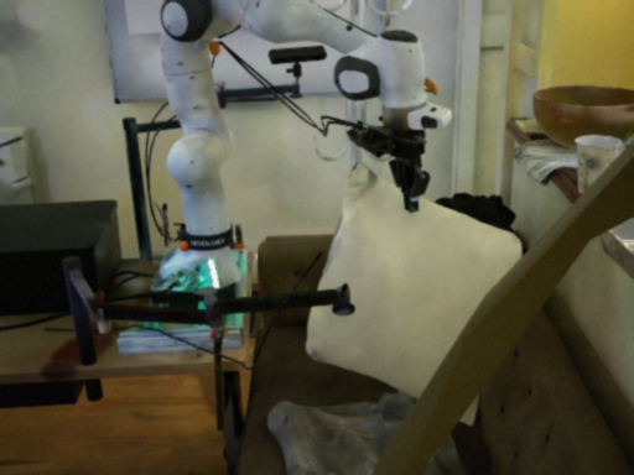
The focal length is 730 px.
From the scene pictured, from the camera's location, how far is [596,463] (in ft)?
4.241

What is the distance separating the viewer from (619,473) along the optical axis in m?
1.263

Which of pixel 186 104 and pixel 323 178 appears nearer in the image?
pixel 186 104

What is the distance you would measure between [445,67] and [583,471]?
2.251 metres

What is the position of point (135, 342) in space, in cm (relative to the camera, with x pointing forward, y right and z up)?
(163.7, -40.4, -23.3)

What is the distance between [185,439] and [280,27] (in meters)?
1.579

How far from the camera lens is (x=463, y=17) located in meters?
3.126

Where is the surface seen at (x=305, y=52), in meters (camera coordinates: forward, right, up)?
(2.124, -0.034, 0.535)

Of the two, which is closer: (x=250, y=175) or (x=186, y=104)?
(x=186, y=104)

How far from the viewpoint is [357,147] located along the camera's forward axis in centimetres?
235.1

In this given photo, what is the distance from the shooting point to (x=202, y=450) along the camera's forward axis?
8.071 feet

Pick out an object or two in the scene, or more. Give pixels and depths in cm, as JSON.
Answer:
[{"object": "patterned towel", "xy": [538, 152], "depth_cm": 180.2}]

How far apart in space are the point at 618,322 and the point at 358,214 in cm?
59.3

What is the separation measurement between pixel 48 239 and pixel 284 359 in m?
0.722

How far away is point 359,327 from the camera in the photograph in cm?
158.4

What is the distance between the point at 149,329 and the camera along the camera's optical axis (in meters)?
1.695

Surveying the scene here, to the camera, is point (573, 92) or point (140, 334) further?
point (573, 92)

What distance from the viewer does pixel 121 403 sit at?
2.726m
